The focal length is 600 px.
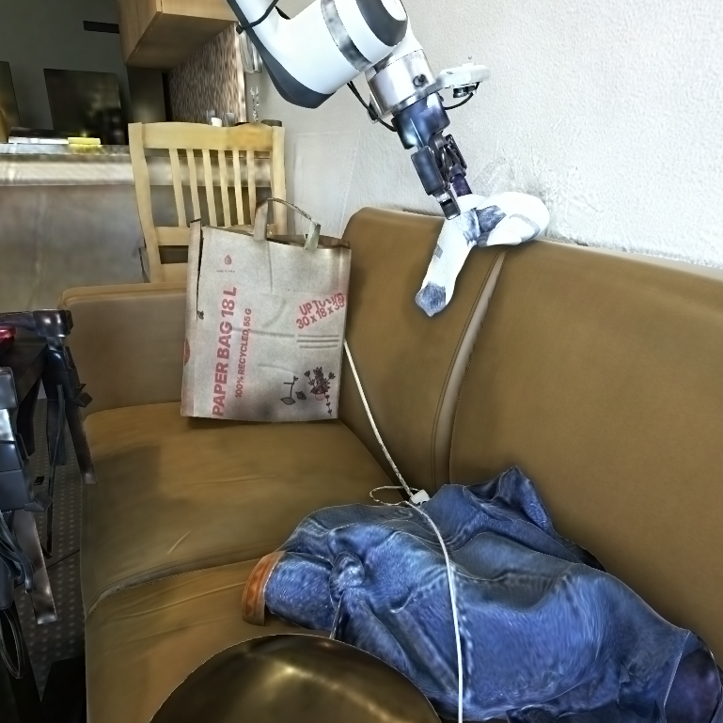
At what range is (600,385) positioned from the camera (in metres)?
0.644

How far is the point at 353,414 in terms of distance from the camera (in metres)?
1.225

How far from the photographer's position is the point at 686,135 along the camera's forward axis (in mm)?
718

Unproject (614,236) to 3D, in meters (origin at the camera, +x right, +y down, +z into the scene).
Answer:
(0.359, -0.176, 0.838)

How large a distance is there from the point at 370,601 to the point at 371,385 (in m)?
0.533

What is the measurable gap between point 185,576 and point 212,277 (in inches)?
21.30

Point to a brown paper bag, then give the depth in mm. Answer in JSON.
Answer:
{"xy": [231, 359], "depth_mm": 1121}

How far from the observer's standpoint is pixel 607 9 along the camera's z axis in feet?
2.655

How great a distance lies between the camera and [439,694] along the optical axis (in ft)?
1.682

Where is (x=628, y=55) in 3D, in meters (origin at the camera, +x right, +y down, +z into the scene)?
(0.350, -0.398, 0.786)

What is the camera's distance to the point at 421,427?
0.960 metres

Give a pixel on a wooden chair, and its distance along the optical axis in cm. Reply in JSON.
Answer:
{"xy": [159, 257], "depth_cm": 199.2}

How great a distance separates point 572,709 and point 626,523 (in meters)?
0.188

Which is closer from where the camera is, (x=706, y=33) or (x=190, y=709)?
(x=190, y=709)

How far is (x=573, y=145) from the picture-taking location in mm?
894

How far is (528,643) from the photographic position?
50.7 cm

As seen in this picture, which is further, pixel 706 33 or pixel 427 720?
pixel 706 33

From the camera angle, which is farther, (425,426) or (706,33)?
(425,426)

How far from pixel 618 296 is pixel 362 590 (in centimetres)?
42.8
